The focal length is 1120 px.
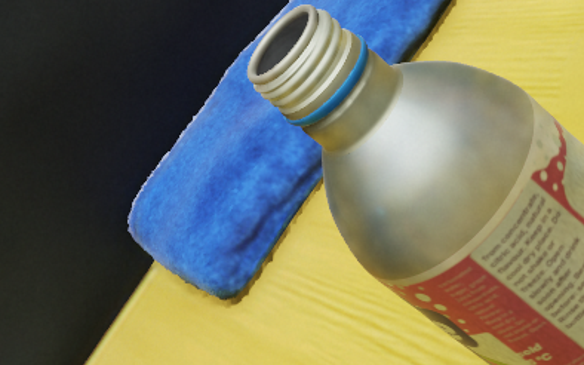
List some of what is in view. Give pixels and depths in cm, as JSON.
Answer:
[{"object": "bottle", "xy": [403, 187], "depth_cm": 27.7}]

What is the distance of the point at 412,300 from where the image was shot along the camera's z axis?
0.985ft

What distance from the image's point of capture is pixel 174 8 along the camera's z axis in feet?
2.55

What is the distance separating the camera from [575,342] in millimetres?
297

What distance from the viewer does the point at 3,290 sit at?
29.71 inches

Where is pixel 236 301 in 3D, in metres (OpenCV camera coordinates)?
(-0.032, 0.070, 0.667)

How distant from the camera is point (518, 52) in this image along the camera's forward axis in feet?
1.93

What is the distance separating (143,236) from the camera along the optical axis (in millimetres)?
761

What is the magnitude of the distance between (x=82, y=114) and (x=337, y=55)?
1.660 feet

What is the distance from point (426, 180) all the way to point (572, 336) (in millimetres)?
63

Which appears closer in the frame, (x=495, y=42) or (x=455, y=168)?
(x=455, y=168)

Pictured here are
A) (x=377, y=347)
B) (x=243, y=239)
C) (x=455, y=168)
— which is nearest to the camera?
(x=455, y=168)

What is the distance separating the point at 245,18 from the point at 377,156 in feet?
1.84

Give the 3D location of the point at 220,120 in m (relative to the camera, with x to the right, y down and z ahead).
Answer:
(-0.047, -0.041, 0.747)

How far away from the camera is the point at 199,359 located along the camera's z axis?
25.98 inches

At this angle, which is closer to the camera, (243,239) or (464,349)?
(464,349)

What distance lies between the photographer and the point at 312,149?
66.4cm

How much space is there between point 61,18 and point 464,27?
258 mm
